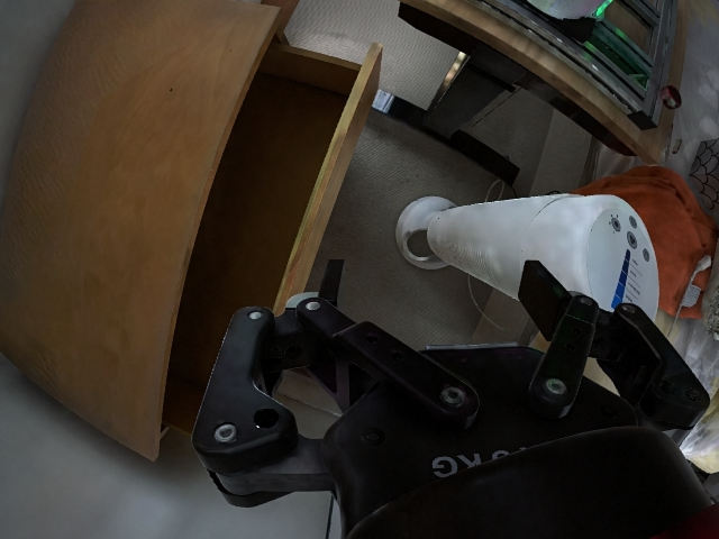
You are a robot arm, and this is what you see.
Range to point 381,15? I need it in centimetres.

106.7 centimetres from the camera.

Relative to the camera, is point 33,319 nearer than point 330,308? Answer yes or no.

no

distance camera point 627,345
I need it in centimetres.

Around 10.3 centimetres.

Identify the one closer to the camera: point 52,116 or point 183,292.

Point 52,116 is nearer the lens.

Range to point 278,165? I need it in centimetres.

I'd estimate 63.8 centimetres.

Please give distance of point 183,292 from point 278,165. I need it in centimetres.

That's roughly 33.5 centimetres.

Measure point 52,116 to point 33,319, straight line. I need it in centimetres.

The distance is about 38.5 centimetres.

